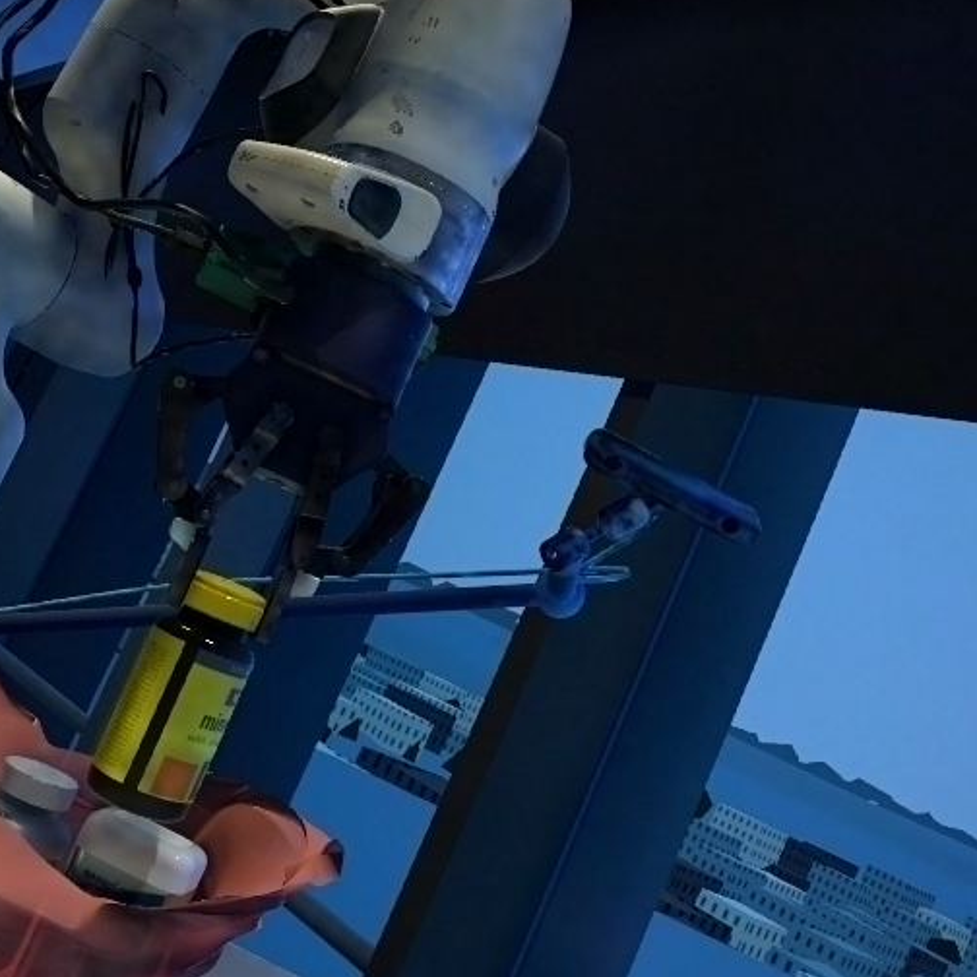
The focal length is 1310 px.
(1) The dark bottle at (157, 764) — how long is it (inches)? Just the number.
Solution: 3.6
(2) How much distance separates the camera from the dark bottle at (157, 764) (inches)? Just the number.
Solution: 22.9
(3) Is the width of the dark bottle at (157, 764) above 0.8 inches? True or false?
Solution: true
